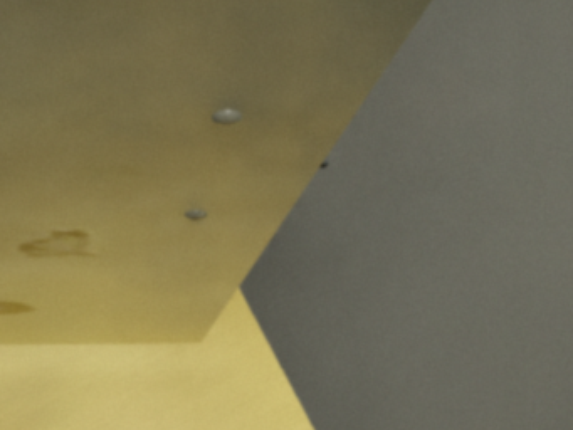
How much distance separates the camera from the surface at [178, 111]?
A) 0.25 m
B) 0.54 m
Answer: A)
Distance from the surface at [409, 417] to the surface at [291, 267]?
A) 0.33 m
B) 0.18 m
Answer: A)
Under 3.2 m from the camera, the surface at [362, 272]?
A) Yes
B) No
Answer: A)
